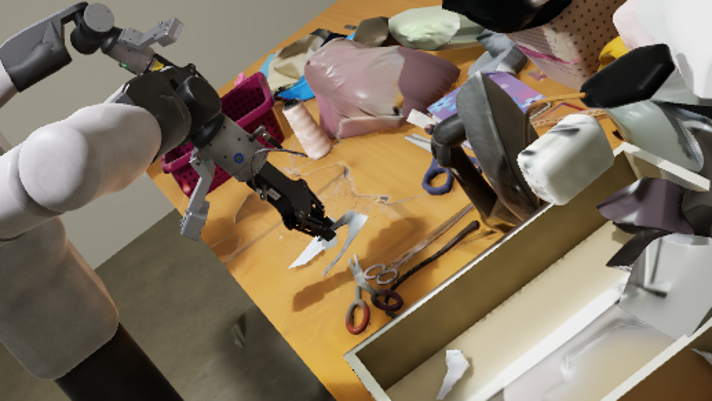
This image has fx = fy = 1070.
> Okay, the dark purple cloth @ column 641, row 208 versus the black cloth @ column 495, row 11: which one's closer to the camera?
dark purple cloth
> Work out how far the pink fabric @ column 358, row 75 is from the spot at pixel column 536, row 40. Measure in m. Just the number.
0.38
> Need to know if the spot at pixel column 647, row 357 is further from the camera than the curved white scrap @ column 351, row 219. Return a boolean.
false
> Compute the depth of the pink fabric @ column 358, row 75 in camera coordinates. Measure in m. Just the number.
1.84
